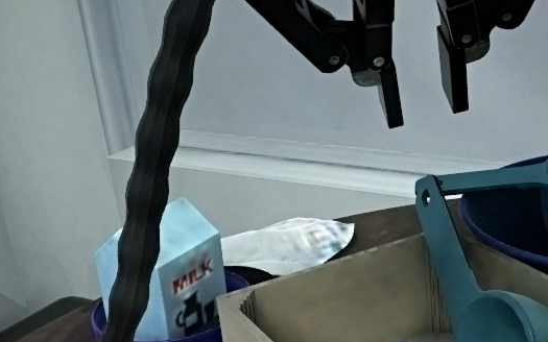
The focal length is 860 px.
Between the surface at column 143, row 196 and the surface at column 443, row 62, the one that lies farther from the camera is the surface at column 443, row 62.
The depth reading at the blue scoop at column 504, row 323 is 39.7 centimetres.
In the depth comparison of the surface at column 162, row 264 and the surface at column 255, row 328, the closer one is the surface at column 255, row 328.
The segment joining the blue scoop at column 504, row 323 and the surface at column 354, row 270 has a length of 7.9 centimetres.
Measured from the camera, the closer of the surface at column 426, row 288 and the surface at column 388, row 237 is the surface at column 426, row 288.
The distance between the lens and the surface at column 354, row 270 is 43.0 centimetres.
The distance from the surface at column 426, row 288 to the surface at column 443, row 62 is 12.7 centimetres.
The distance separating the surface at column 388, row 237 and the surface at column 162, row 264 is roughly 20.1 centimetres.
